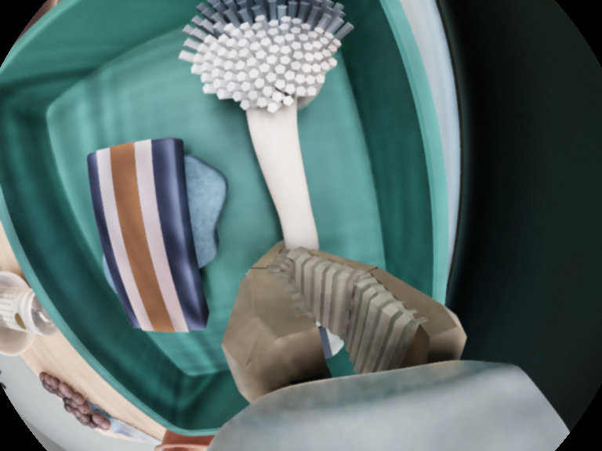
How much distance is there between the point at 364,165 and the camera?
17.4 cm

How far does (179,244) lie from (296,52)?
0.115 m

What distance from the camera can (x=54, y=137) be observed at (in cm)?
10.5

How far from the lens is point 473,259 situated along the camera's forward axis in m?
0.261

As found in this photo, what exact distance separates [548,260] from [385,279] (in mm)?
231

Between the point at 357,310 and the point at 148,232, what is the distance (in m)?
0.117

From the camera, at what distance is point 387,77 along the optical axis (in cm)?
10.4

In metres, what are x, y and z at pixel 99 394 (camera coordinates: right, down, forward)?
(-0.311, 0.261, 0.196)

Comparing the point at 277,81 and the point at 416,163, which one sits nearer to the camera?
the point at 277,81

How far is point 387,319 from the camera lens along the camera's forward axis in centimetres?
6.8

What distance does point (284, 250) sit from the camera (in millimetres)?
128

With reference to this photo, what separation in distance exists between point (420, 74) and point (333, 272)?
10.6 centimetres

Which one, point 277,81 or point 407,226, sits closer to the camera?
point 277,81

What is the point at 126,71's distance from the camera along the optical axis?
110mm

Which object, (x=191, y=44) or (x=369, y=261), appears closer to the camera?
(x=191, y=44)

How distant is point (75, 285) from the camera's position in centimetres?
11.0

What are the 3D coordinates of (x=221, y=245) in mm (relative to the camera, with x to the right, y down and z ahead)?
(-60, 15, 169)
